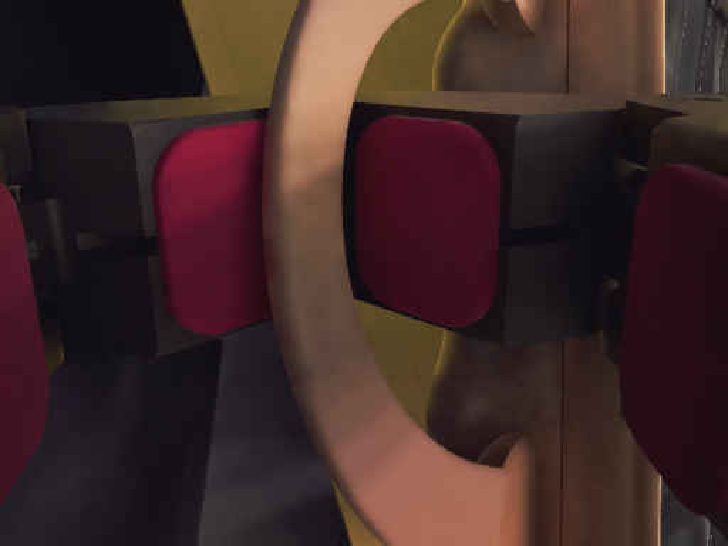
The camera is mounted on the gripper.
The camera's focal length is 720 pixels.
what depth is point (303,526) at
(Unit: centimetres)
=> about 107.5 centimeters
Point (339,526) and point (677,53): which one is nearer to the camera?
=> point (677,53)
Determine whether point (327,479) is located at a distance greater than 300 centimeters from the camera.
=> no
